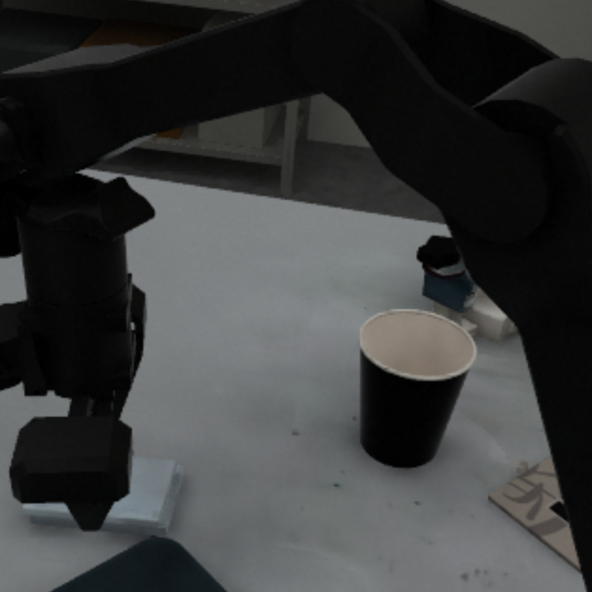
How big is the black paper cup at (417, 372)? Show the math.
Real span ≈ 12.2 cm
Endpoints: (417, 309), (417, 467)
Span in pixels = 467 - 309 = 158 px
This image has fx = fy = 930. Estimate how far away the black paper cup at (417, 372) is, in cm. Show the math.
Depth = focal length · real span / span in pixels = 930 · 12.2 / 158 = 71.8 cm
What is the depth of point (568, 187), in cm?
30.2
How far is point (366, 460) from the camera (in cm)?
72.4
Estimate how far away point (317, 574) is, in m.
0.628
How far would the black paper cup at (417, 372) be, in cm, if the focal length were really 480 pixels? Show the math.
Depth = focal length · real span / span in pixels = 480 · 12.2 / 158 = 37.1 cm
